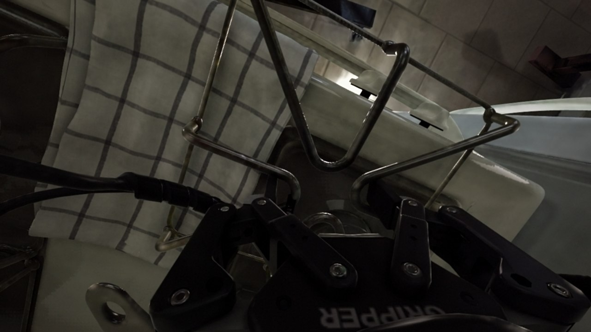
* **the stove knob at (434, 117) range from camera:** 25.4 cm.
* **greater camera distance (the spot at pixel (41, 165), the grate at (489, 116)):** The grate at (489, 116).
* **estimated 3D distance, the grate at (489, 116) to the stove knob at (434, 117):** 8.7 cm.
* **the spot at pixel (191, 318) depth from viewpoint:** 6.3 cm.
